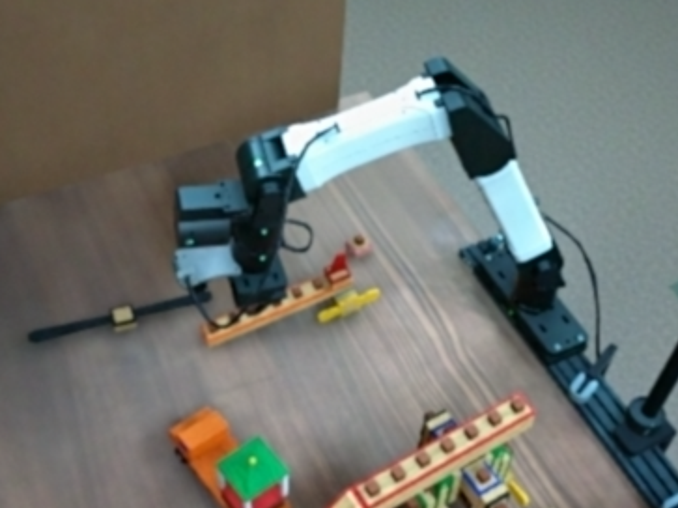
The z-distance from the camera to the lorry seen at (211, 437) is 1.22m.
The z-distance from the camera to pixel (292, 15) is 1.55m.
The estimated depth of the green-roofed toy seen at (256, 479) from the camera is 1.11m.
The depth of pixel (570, 284) is 2.48m.
In camera coordinates, pixel (36, 434) has a depth of 1.27m.
